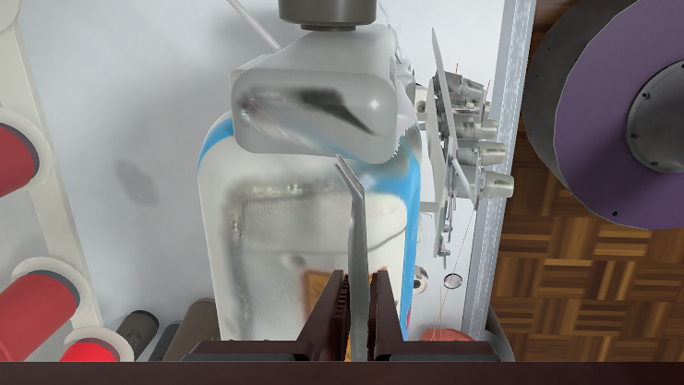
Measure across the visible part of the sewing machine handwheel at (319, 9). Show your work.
Physical size ≈ 7.3 cm
Opposite edges: (278, 9), (376, 9)
Size in the image = 376 − 278 = 98 px
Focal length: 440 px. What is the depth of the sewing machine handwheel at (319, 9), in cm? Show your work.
Distance = focal length × physical size ÷ size in the image = 440 × 7.3 ÷ 98 = 32.8 cm
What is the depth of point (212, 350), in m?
0.095
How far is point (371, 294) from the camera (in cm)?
14.9
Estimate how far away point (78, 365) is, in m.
0.083
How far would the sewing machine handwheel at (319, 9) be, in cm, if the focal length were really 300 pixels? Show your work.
Distance = focal length × physical size ÷ size in the image = 300 × 7.3 ÷ 98 = 22.3 cm
